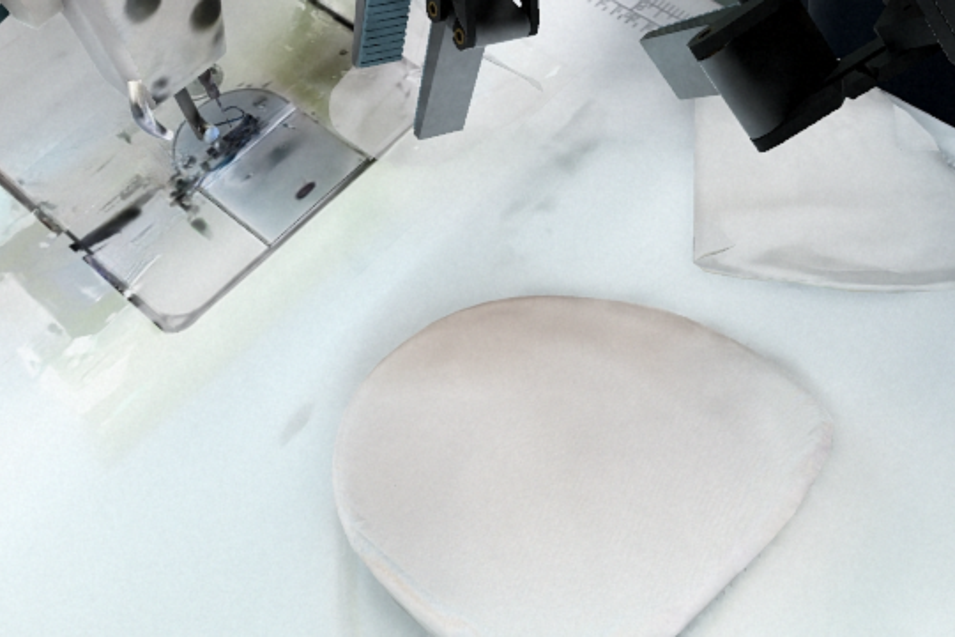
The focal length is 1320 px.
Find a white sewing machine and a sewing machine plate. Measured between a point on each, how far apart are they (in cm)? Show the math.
White sewing machine: pixel (144, 55), depth ≈ 56.2 cm
Sewing machine plate: pixel (273, 199), depth ≈ 63.8 cm
Offset across the image ≈ 6.8 cm
Depth offset = 63.8 − 56.2 = 7.6 cm
Distance = √(offset across the image² + depth offset²) = √(6.8² + 7.6²) = 10.2 cm
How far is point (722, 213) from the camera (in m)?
0.577
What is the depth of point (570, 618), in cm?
48.4
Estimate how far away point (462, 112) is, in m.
0.579
